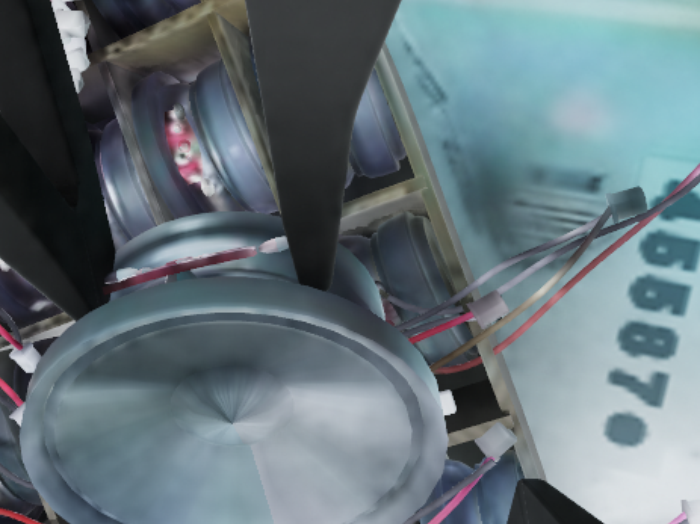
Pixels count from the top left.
At what distance from the camera does the surface at (658, 339) appear in centimetres? Number only.
27.5
At what distance from the camera does the surface at (628, 135) appear in centimetres? Number only.
27.3
At what distance from the camera does the surface at (649, 130) appear in centimetres? Number only.
27.3
